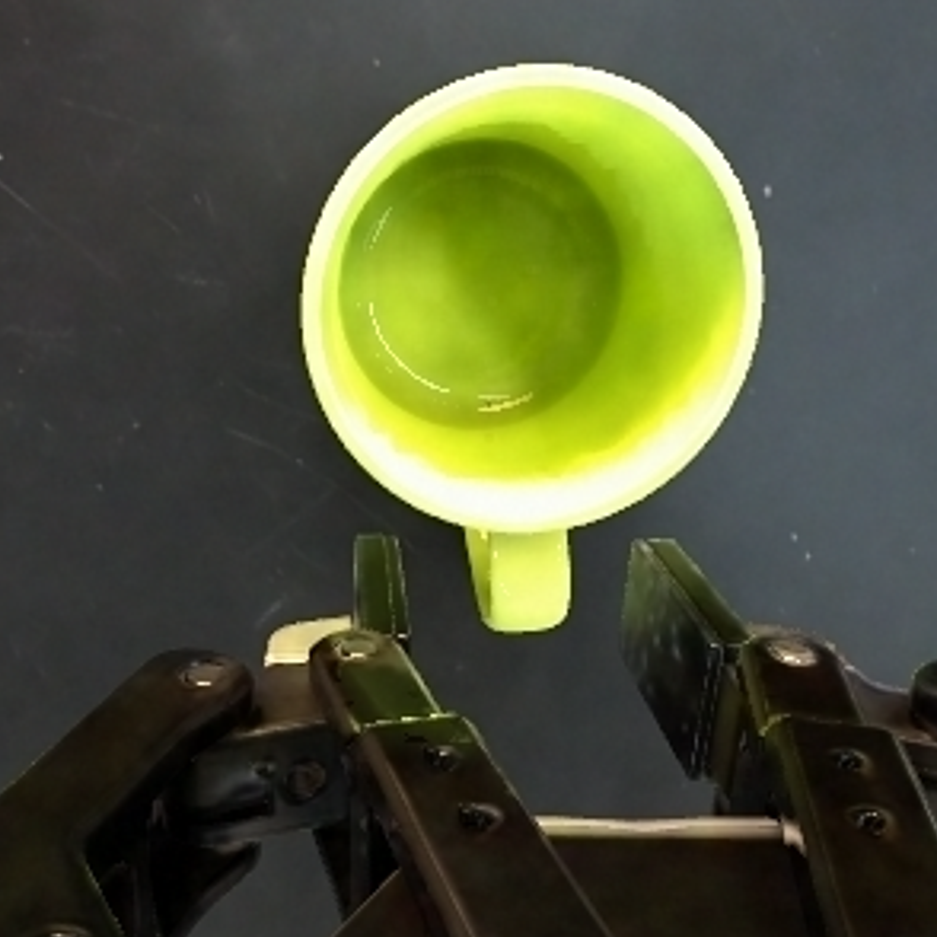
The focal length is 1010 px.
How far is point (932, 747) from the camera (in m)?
0.115
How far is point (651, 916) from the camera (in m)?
0.084
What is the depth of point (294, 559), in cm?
30.4
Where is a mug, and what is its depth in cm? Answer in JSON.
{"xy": [511, 313], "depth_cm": 27.3}
